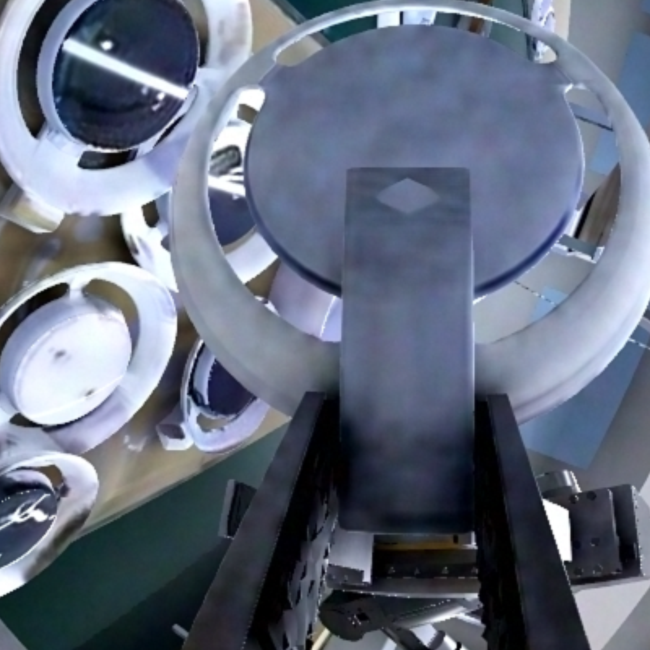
Find the distance between the fixture at pixel 95,49 and the camera. Use inches. A rough figure will do.
7 inches.
Find the distance between pixel 49,390 and the camera. Use inches. A rough figure will do.
9 inches.
Find the distance between pixel 436,550 and the camera. Use inches. A rough figure will do.
9 inches.
Find the distance between pixel 338,621 and the camera. Use inches. A rough figure will do.
21 inches.
